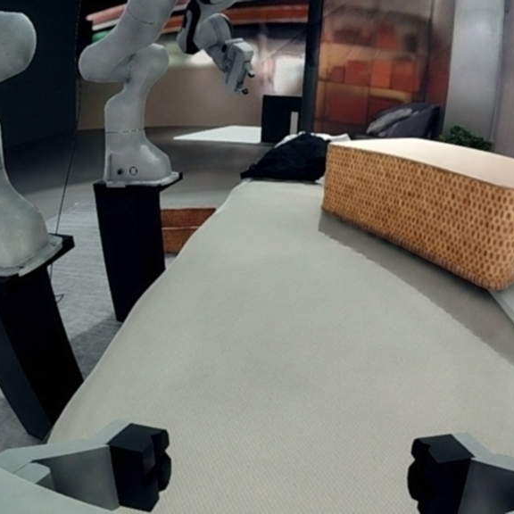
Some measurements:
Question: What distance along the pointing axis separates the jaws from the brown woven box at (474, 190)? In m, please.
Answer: The forward distance from the fingertips along the tool axis to the brown woven box at (474, 190) is 0.30 m.

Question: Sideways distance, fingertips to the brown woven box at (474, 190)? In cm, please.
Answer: The lateral move that lines the hand up with the brown woven box at (474, 190) is 22 cm right.

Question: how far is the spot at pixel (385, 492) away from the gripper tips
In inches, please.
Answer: The gap between the jaw tips and the spot at pixel (385, 492) is about 7 in.

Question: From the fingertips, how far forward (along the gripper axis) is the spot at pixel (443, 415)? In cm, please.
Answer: Projected onto the approach axis, the distance from the fingertips to the spot at pixel (443, 415) comes to 17 cm.

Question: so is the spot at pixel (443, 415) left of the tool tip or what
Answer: No

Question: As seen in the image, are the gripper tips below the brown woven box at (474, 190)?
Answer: Yes.

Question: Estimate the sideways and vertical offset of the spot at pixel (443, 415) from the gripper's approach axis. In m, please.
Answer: The sideways and vertical offset from the gripper's axis to the spot at pixel (443, 415) is 0.12 m right and 0.07 m down.

